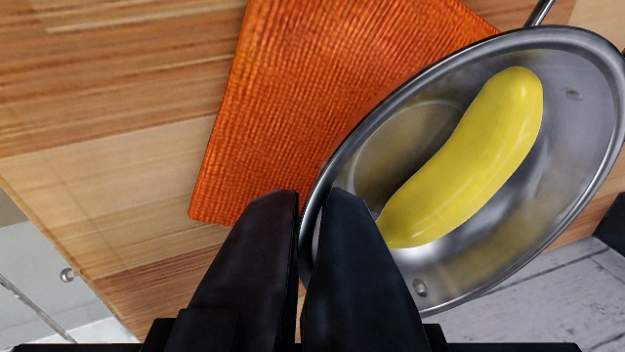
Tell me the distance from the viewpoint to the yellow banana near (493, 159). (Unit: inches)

It's about 3.3 in away.

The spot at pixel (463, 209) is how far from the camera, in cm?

The spot at pixel (463, 209) sits about 9.3 cm away.

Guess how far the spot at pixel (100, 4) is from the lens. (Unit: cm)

Around 8.1 cm.

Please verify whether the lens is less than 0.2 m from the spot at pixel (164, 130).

yes

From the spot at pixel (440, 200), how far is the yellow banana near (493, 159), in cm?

1.9 cm or so.

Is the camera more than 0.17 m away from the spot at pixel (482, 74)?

no

